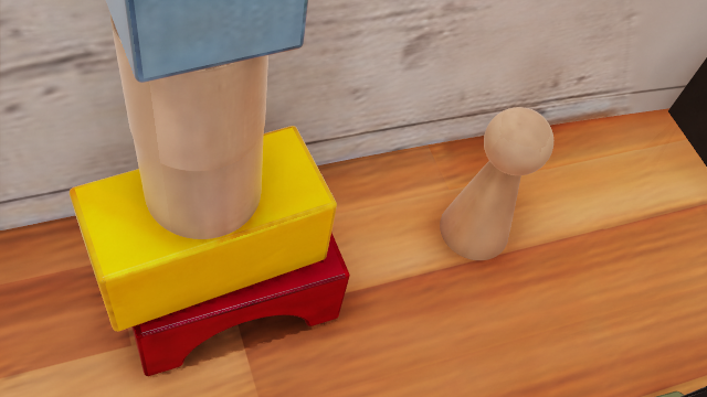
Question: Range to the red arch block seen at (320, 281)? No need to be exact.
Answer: 0.22 m.

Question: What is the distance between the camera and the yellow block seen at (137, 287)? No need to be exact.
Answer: 0.18 m.

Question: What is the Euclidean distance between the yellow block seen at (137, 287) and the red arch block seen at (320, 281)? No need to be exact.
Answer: 0.05 m.

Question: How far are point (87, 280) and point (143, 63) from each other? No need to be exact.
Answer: 0.13 m.

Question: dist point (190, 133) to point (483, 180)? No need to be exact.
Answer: 0.12 m.

